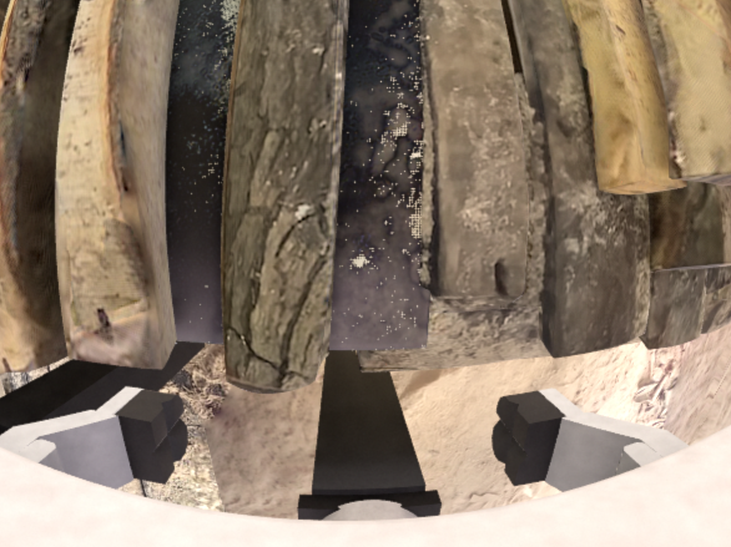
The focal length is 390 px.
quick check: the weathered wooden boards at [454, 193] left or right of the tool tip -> right
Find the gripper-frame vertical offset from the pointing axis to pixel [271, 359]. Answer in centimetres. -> down: 9.6 centimetres
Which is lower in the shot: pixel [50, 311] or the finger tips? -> the finger tips
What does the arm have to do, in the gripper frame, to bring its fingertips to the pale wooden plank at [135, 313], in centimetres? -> left: 16.2 centimetres; down: 2.7 centimetres; forward: 18.3 centimetres
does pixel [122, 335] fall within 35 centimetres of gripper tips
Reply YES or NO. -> YES
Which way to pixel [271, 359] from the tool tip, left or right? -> left
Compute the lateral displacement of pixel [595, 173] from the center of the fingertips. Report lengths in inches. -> right: 11.5 inches
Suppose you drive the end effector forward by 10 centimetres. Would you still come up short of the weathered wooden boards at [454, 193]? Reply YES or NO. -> YES
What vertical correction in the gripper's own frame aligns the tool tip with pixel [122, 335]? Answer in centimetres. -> down: 4.7 centimetres
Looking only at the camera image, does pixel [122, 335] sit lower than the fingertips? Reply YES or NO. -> NO
